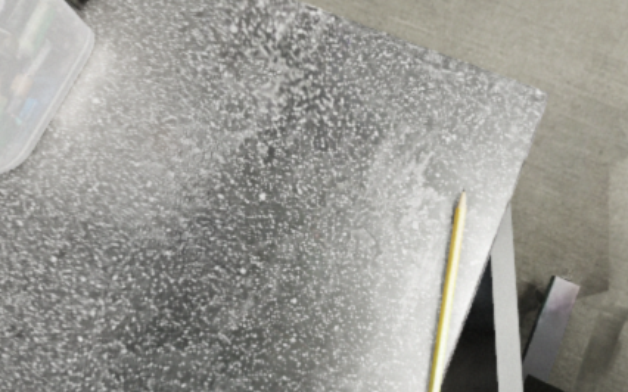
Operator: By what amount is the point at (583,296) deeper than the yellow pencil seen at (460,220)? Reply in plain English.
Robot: 806 millimetres.
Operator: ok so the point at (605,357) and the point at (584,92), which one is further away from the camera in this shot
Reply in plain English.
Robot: The point at (584,92) is more distant.
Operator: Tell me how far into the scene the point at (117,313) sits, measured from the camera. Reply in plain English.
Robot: 278 millimetres from the camera.
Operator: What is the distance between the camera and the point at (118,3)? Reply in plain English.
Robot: 329 millimetres, roughly.
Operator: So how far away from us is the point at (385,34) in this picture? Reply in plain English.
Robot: 314 millimetres from the camera.
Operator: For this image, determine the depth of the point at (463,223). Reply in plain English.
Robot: Maybe 274 millimetres.
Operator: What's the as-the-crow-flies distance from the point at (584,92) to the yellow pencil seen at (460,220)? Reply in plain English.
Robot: About 1213 millimetres.
